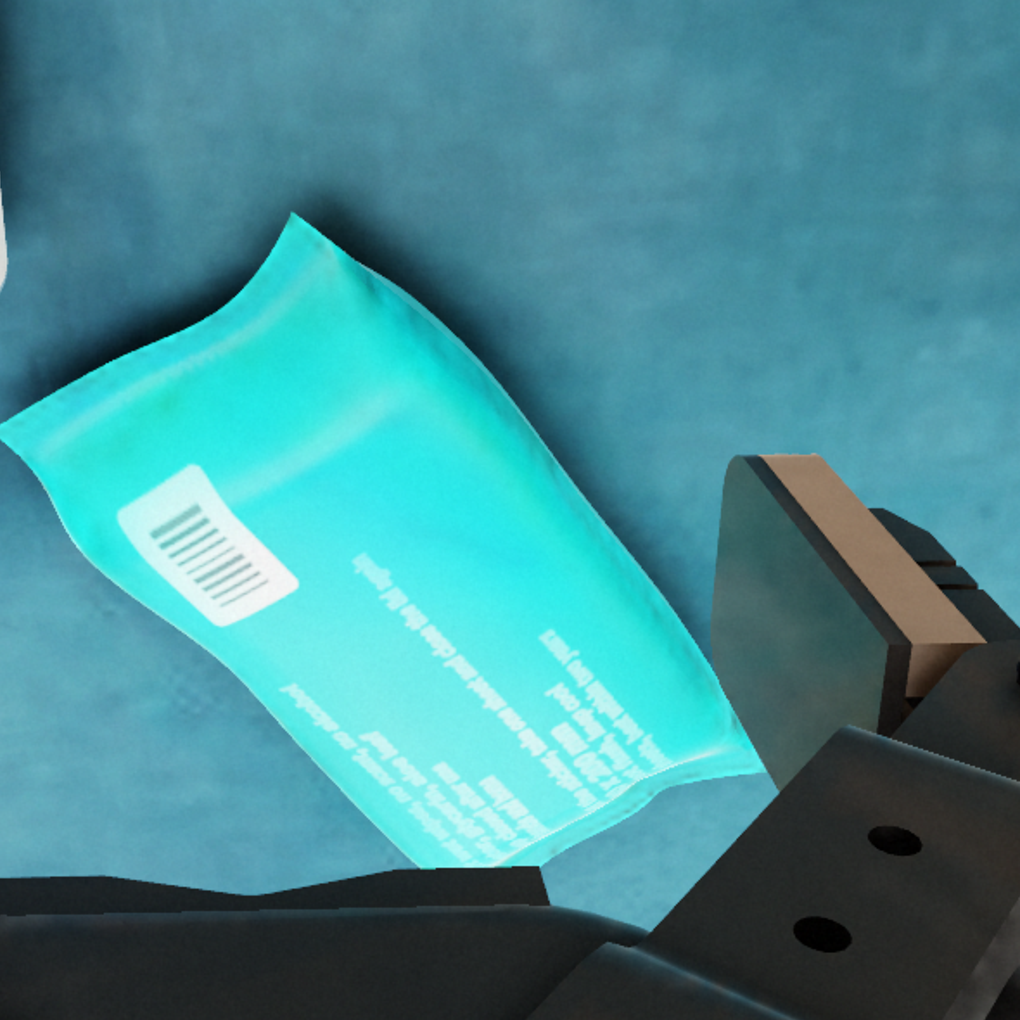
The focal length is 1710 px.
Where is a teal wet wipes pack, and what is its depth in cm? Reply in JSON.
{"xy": [348, 548], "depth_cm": 38.7}
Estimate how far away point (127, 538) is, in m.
0.387
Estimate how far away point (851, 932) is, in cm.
7.6
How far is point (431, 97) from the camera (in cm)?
37.1
